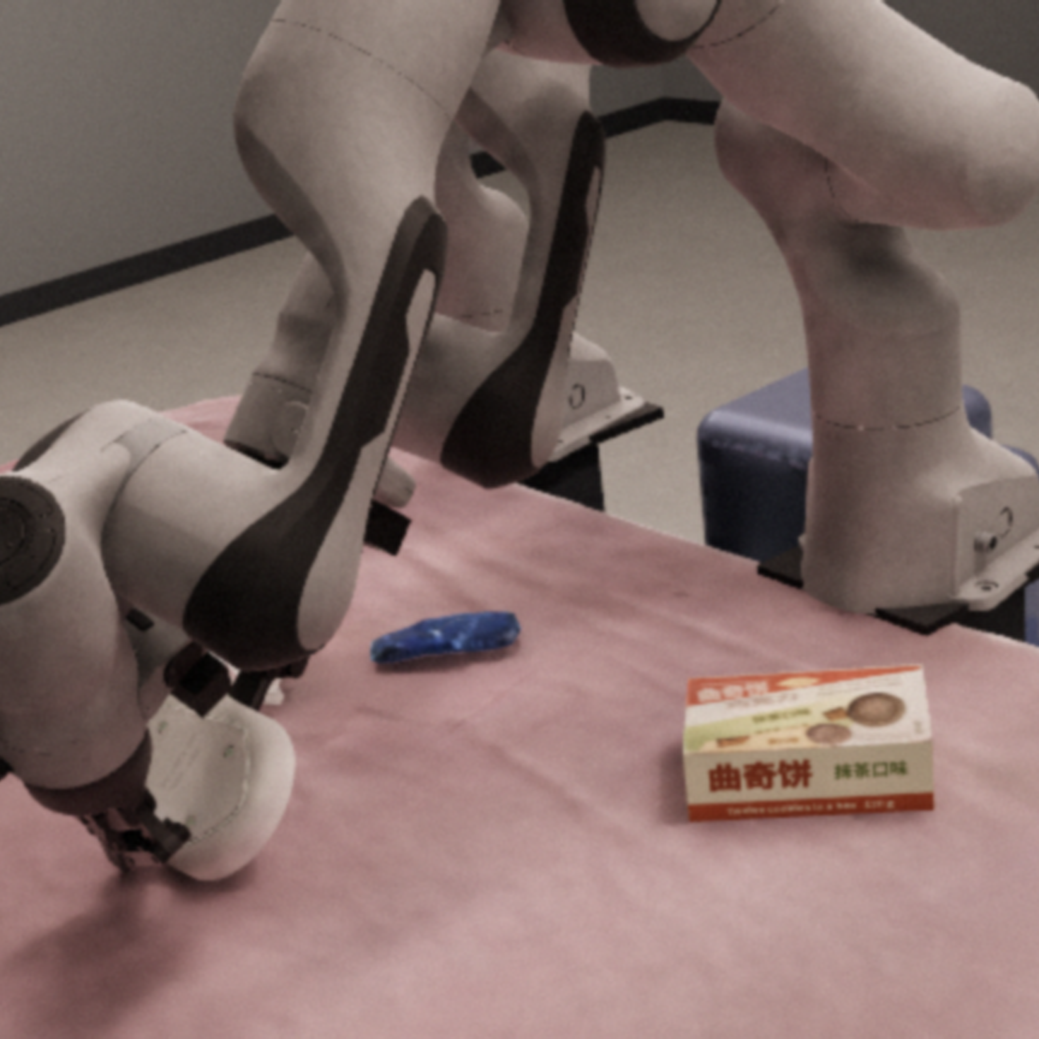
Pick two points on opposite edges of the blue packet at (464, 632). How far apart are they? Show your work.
Physical size ≈ 11.2 cm
Edges: (370, 645), (519, 626)
Apparent size = √((519 - 370)² + (645 - 626)²) = 150 px
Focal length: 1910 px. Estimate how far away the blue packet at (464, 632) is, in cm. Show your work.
Distance from the camera = focal length × physical size / apparent size = 1910 × 11.2 / 150 = 142.6 cm
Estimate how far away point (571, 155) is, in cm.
126.3
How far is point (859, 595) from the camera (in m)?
1.402
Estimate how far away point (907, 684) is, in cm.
120.4
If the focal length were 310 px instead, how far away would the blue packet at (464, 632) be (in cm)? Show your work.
Distance from the camera = focal length × physical size / apparent size = 310 × 11.2 / 150 = 23.1 cm
